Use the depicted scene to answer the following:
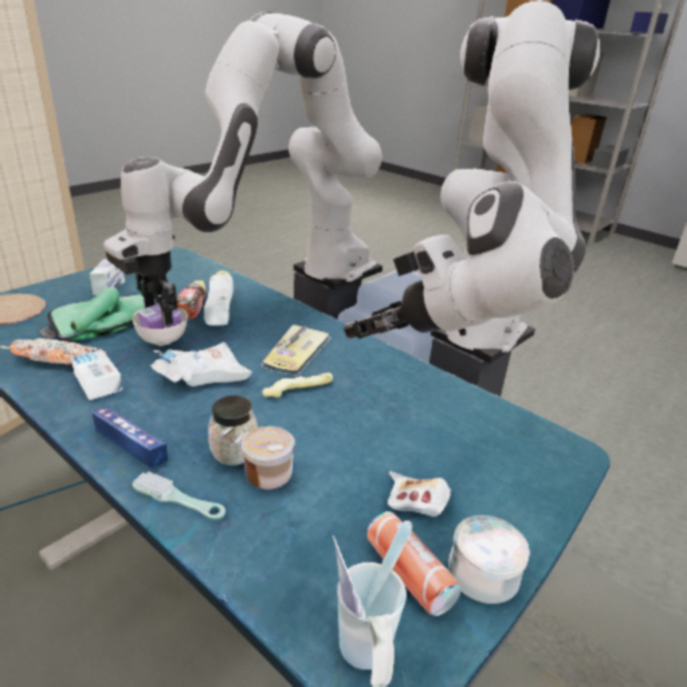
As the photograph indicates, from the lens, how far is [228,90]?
3.775 ft

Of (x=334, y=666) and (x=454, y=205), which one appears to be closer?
(x=334, y=666)

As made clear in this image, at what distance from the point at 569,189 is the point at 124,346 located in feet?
3.150

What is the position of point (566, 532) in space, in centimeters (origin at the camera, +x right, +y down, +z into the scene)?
(34.7, 29.3, 92.0)

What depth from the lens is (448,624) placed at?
77.0 centimetres

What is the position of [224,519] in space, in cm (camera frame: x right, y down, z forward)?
(-18.0, 26.8, 89.8)

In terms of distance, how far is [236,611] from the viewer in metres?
0.767

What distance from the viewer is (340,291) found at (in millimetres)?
1681

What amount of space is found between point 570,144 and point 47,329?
114.2 centimetres

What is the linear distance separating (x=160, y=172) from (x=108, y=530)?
115.0cm

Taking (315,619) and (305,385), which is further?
(305,385)

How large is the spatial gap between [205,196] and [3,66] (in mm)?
1064

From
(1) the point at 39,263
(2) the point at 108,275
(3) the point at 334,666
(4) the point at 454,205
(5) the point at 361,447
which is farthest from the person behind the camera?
(1) the point at 39,263

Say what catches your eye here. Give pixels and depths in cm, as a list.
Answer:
- jar (231, 436): 96.1 cm
- white cup (381, 627): 64.7 cm
- round woven coaster (27, 302): 144.5 cm
- razor (301, 350): 131.9 cm

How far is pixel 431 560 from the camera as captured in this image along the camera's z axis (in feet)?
2.590

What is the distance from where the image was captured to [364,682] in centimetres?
69.7

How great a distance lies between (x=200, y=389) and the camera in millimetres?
1187

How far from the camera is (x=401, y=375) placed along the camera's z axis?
4.198ft
